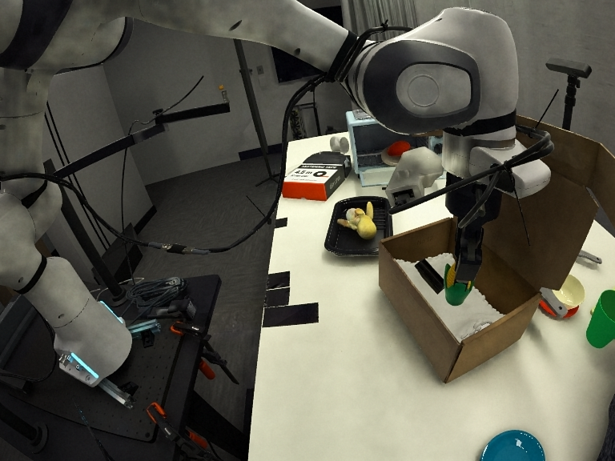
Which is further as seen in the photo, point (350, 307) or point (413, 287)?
point (350, 307)

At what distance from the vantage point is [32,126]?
0.24 meters

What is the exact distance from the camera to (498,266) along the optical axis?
0.39m

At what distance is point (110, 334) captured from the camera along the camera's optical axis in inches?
17.53

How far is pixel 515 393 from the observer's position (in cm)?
29.3

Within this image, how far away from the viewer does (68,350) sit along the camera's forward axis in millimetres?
380

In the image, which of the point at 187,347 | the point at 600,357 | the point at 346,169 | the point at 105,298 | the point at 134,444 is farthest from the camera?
the point at 346,169

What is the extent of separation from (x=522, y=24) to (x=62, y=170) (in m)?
1.74

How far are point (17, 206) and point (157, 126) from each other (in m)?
0.37

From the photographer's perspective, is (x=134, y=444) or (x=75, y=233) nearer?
(x=134, y=444)

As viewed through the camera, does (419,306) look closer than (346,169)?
Yes

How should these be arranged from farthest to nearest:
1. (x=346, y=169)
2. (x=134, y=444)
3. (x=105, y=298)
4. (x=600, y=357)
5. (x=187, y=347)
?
(x=346, y=169), (x=105, y=298), (x=187, y=347), (x=134, y=444), (x=600, y=357)

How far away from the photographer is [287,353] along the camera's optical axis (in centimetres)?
45.2

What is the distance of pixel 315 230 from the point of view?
0.75 metres

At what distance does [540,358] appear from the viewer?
31.9 centimetres

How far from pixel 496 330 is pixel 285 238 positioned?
1.792 feet

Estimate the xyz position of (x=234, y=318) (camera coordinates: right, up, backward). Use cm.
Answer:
(-41.9, -50.1, -156.2)

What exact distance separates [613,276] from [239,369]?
1465mm

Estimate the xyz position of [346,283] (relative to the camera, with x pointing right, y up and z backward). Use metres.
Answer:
(0.078, -0.106, -0.566)

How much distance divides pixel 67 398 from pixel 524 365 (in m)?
0.91

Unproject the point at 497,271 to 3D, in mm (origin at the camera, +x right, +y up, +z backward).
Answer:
(306, -66, -392)

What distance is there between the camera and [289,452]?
1.007 ft

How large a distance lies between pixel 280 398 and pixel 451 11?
524 millimetres
